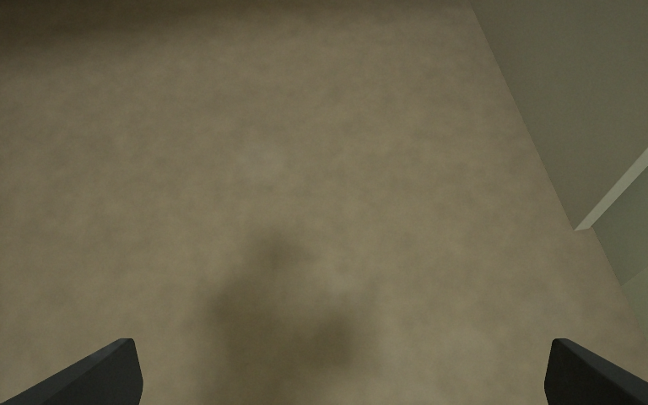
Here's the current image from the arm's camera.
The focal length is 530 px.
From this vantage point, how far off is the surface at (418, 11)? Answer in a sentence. The camera is 74.9 cm from the surface at (418, 11).
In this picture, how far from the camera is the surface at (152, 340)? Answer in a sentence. It's roughly 53.4 cm from the lens.
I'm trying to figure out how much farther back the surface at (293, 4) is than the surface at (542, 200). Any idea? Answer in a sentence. Depth difference is 16.5 cm.
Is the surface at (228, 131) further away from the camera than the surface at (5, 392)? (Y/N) Y
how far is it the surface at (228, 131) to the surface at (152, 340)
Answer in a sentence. It comes to 26.6 cm.
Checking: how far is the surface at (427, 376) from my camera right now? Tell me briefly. 50.9 cm from the camera.
